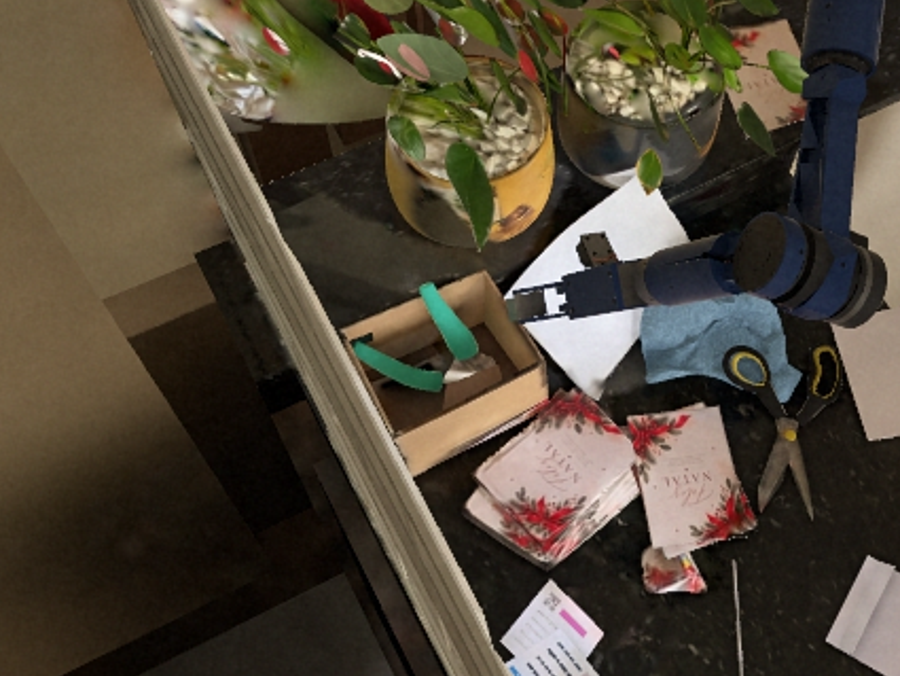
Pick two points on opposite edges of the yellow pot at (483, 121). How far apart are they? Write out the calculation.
Actual span ≈ 17.6 cm
Edge pixels: (385, 119), (565, 53)
Span in pixels = √((565 − 385)² + (119 − 53)²) = 192 px
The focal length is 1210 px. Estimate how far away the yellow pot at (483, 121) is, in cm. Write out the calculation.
Depth = focal length × actual span / span in pixels = 1210 × 17.6 / 192 = 110.9 cm
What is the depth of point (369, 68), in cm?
106.7
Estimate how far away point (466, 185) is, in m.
1.04
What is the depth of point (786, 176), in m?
1.44
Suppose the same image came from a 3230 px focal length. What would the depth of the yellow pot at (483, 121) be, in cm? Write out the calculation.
Depth = focal length × actual span / span in pixels = 3230 × 17.6 / 192 = 296.1 cm
